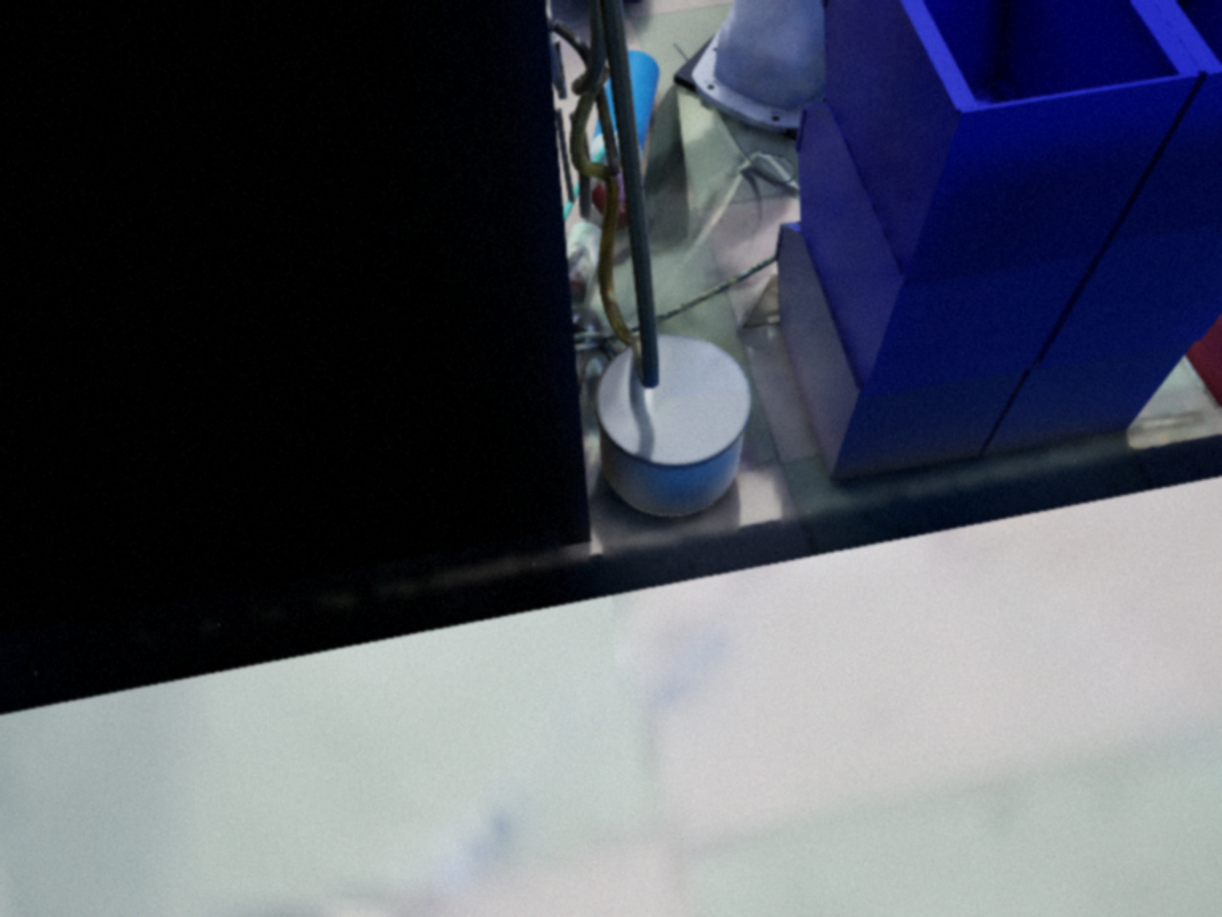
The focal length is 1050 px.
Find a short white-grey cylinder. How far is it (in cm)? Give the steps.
Position in the image: (662, 446)
Edge pixels: (673, 334), (673, 515)
Size in pixels = 515 - 334 = 181 px
Actual size ≈ 14.6 cm
Distance from the camera = focal length * actual size / size in pixels = 1050 * 14.6 / 181 = 84.7 cm
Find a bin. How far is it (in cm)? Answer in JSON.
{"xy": [890, 338], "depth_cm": 70.8}
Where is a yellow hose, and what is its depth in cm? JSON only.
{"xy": [646, 347], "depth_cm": 73.5}
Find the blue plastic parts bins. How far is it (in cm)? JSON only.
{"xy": [1036, 400], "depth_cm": 82.5}
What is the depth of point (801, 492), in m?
0.879
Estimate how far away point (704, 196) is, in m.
1.046
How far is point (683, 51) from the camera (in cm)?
115.2
